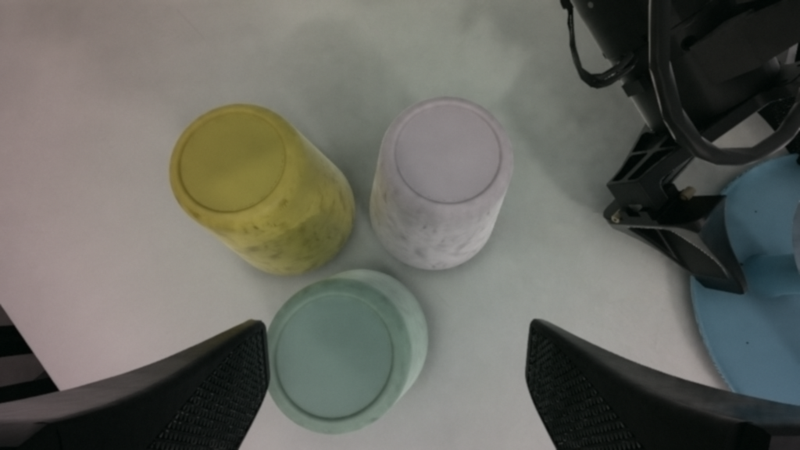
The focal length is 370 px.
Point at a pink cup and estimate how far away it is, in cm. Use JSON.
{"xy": [459, 168], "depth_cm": 15.2}
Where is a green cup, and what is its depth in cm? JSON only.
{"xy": [366, 323], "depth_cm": 14.1}
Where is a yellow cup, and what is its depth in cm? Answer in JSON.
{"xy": [220, 162], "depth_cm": 15.5}
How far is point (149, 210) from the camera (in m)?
0.239
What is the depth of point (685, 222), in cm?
17.0
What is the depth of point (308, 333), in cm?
14.0
